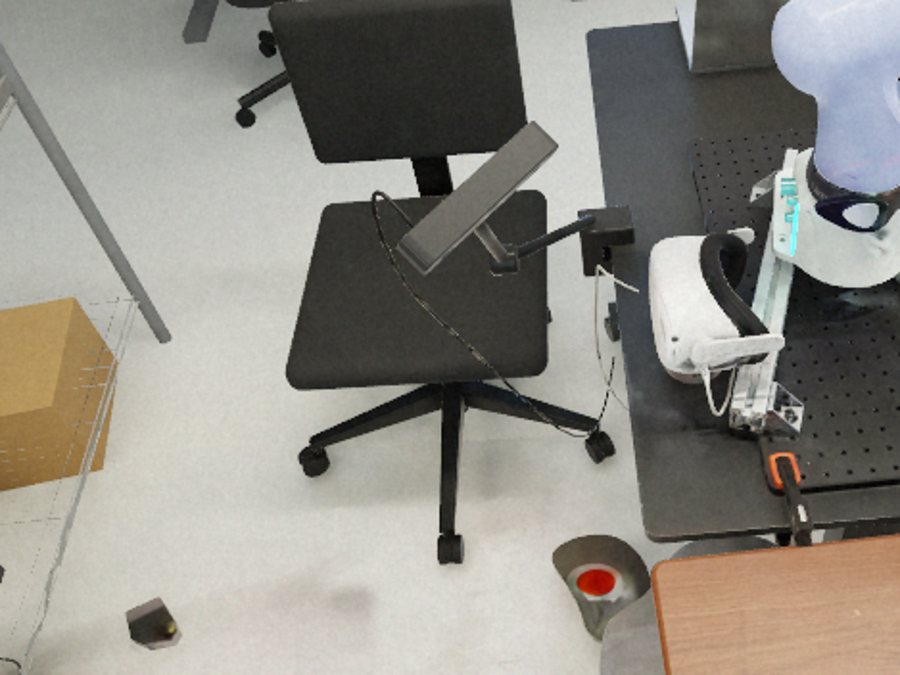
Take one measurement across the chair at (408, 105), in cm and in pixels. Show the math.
Physical size ~ 40.6 cm
Edge pixels: (303, 119), (523, 90)
Size in the image = sqrt((523 - 303)**2 + (119 - 90)**2) = 222 px
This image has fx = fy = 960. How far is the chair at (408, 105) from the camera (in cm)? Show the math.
Distance from the camera = focal length * physical size / size in the image = 960 * 40.6 / 222 = 175.6 cm
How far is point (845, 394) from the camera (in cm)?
112.0
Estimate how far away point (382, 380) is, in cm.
162.2
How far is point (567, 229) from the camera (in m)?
1.256
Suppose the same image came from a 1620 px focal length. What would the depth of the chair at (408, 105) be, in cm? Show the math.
Distance from the camera = focal length * physical size / size in the image = 1620 * 40.6 / 222 = 296.3 cm
